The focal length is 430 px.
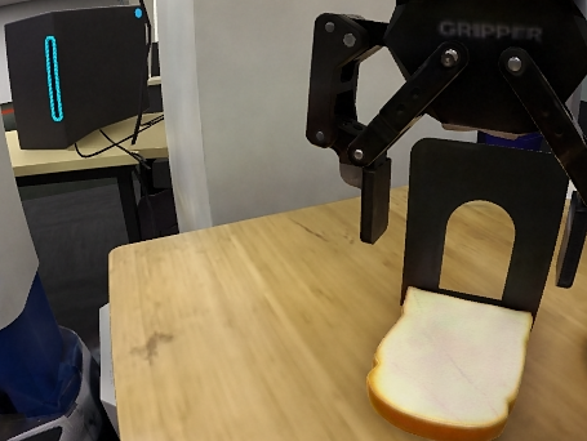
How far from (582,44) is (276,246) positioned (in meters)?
0.39

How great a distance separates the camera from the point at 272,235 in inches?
19.91

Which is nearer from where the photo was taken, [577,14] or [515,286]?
[577,14]

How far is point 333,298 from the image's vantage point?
15.17 inches

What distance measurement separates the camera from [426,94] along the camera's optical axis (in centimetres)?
14.8

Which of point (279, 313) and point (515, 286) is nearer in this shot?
point (515, 286)

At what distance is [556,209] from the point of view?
263 mm

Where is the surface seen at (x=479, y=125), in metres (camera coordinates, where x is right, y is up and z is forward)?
(0.070, 0.035, 0.148)

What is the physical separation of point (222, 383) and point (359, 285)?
166 millimetres

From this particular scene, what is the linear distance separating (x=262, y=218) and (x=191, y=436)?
0.33 meters

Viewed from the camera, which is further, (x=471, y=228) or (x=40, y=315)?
(x=40, y=315)

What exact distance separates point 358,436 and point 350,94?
0.20 meters

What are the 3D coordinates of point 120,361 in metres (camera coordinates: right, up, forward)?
(-0.140, -0.115, 0.315)

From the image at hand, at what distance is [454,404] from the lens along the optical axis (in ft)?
0.76

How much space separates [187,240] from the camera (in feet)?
1.65

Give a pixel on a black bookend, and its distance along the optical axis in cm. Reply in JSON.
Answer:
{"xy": [542, 205], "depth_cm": 26.7}

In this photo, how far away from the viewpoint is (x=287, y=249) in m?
0.47

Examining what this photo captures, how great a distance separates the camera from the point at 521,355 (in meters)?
0.26
